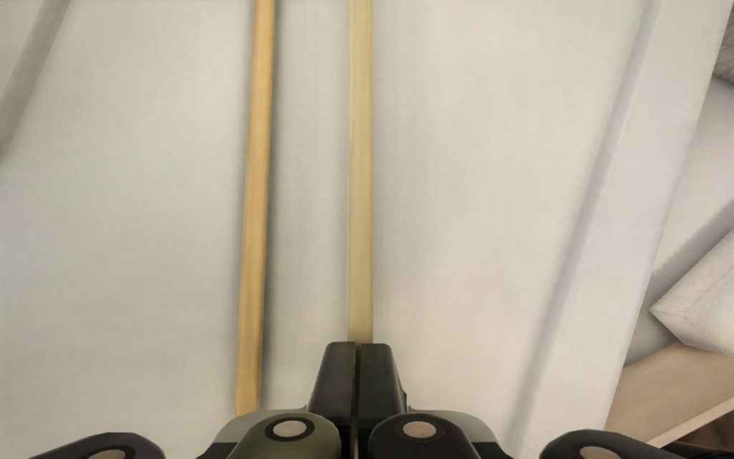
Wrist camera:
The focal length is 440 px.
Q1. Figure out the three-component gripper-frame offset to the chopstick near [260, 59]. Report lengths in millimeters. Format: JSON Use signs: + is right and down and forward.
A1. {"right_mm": -27, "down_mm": -80, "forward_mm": 26}

